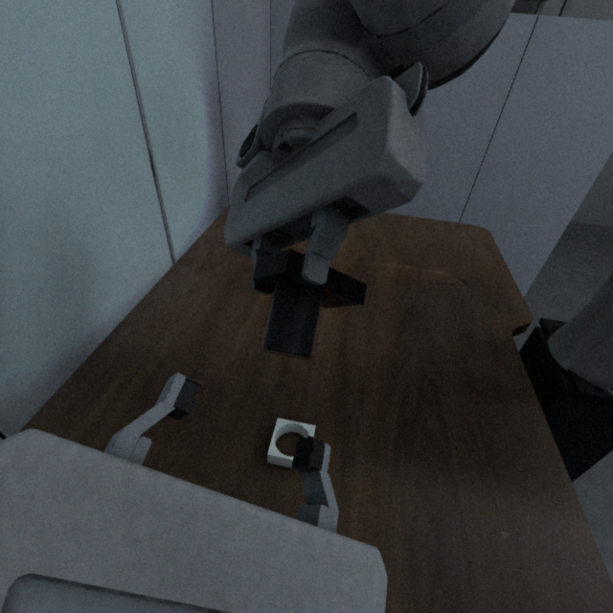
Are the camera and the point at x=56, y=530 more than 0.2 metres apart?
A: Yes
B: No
B
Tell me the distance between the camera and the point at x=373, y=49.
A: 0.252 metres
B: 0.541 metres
A
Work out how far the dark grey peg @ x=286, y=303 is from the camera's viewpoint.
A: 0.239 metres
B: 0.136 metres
A
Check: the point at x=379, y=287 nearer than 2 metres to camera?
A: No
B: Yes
B
